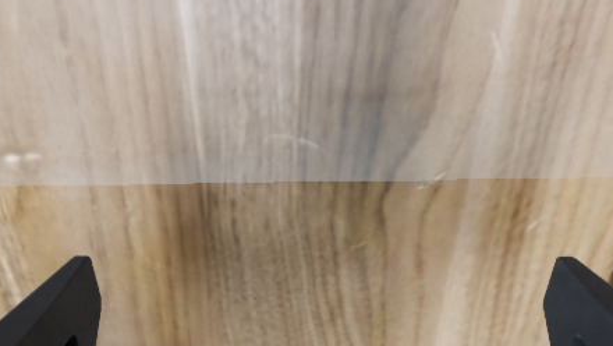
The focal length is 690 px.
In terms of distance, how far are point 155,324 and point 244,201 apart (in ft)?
0.30

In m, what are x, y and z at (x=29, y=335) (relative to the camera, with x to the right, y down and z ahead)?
(-0.042, 0.024, 0.104)

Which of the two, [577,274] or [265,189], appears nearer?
[577,274]

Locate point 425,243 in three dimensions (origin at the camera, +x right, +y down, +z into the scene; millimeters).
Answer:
(52, 31, 301)

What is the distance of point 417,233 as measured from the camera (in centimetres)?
29.7

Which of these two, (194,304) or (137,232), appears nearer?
(137,232)

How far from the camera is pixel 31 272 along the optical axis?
30.2 cm

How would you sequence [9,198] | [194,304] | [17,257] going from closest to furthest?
[9,198], [17,257], [194,304]

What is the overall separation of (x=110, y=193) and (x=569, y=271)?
0.19 meters

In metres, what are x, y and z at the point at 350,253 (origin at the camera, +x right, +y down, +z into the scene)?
(0.019, 0.035, 0.303)

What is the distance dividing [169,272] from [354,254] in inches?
3.24

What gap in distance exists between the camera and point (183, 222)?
28.6cm

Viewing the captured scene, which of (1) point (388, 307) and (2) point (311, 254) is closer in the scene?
(2) point (311, 254)

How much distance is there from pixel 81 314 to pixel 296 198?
0.522 ft

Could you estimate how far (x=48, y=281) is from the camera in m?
0.12

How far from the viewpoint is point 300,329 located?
1.104ft

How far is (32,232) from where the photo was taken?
286 mm

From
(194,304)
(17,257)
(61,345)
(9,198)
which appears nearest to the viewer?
(61,345)

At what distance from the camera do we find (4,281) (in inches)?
12.00

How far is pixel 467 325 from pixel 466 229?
0.07 metres

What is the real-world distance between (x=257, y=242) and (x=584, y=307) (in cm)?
18.9

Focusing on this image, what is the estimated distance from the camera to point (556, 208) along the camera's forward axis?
0.954ft

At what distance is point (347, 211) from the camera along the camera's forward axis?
0.29 m
